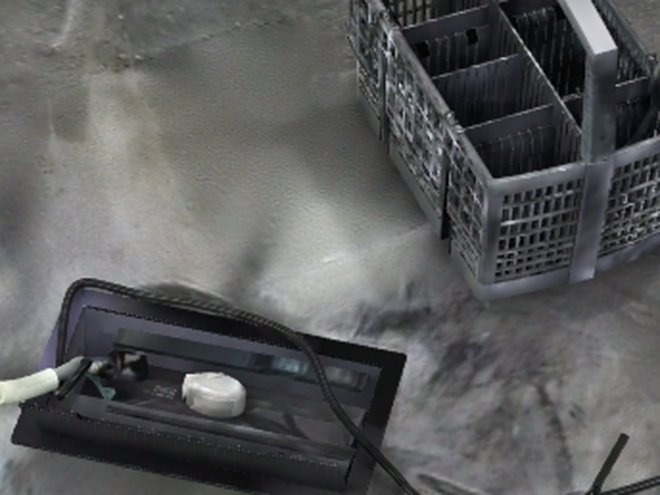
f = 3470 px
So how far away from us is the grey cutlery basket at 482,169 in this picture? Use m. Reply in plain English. I'd say 2.20 meters.
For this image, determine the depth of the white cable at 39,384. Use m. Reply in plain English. About 2.20 meters from the camera.
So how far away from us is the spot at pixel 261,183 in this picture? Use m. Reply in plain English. Close to 2.35 meters.
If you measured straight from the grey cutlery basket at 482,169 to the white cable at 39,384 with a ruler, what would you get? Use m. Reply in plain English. Somewhere around 0.31 meters.
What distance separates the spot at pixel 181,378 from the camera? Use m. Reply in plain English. Roughly 2.27 meters from the viewpoint.
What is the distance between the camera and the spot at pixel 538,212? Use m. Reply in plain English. Approximately 2.24 meters.
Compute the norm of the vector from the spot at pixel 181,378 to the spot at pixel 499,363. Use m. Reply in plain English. The distance is about 0.21 meters.
